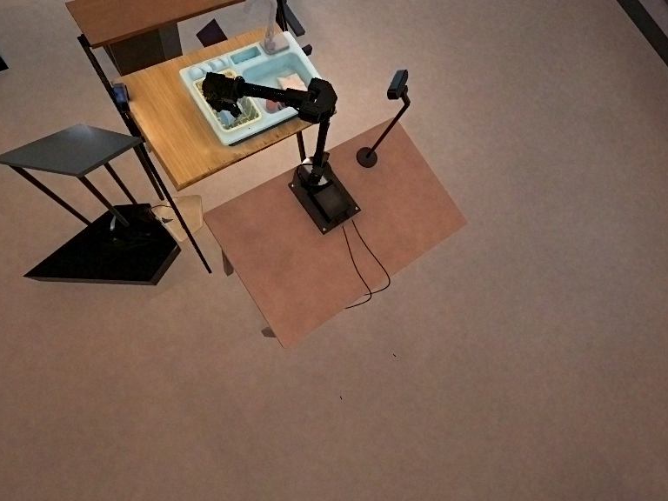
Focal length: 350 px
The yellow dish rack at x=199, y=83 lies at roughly 39.2 inches from the camera.
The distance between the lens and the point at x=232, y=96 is 32.2 inches.
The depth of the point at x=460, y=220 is 50.0 inches.
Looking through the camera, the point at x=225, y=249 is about 40.0 inches away.
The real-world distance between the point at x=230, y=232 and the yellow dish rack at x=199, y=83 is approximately 17.3 inches.
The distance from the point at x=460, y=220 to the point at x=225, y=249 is 32.1 inches.
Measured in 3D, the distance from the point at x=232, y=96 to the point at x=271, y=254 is 17.6 inches.
